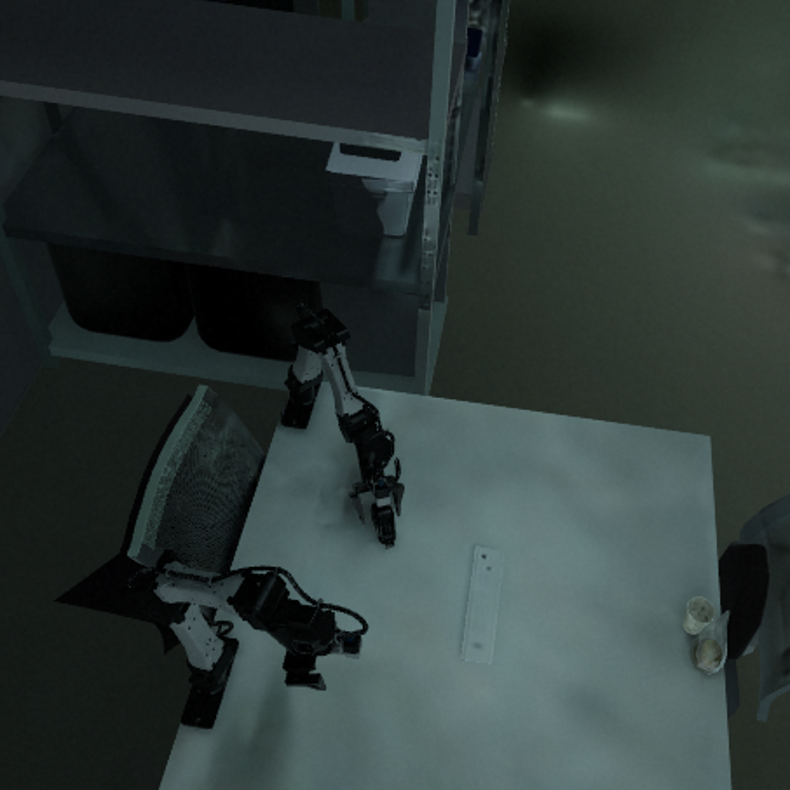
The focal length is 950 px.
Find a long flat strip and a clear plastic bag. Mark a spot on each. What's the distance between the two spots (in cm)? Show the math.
Long flat strip: at (489, 564), depth ≈ 234.2 cm
Clear plastic bag: at (715, 647), depth ≈ 213.1 cm
Offset in the image plane ≈ 52.3 cm
Depth offset = 234.2 − 213.1 = 21.1 cm
Straight-line distance = √(offset in the image plane² + depth offset²) = √(52.3² + 21.1²) = 56.4 cm
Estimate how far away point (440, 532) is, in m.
2.390
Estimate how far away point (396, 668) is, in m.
2.148
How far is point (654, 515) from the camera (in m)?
2.481
